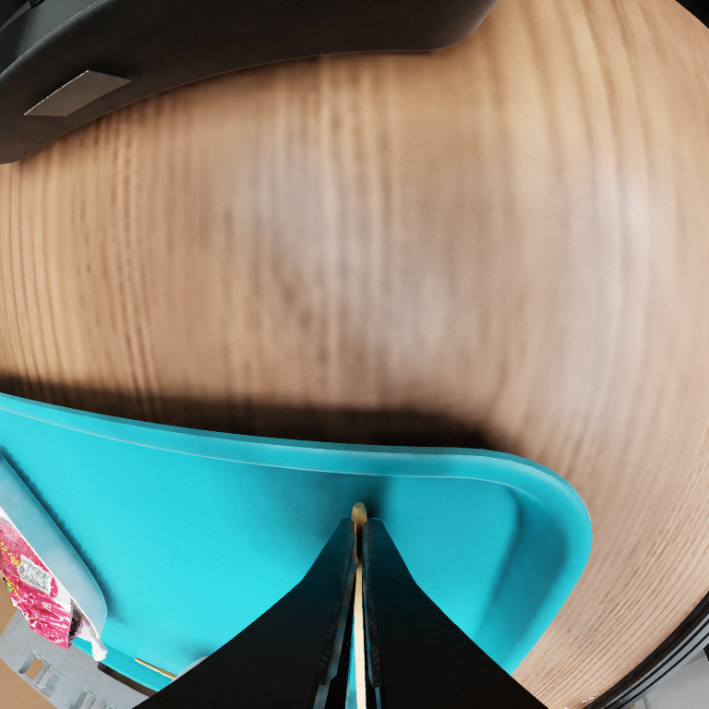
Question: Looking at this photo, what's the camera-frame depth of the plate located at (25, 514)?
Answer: 112 millimeters, roughly.

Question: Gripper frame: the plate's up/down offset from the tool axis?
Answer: Go 36 millimeters down.

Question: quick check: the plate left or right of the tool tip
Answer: Easy: left.

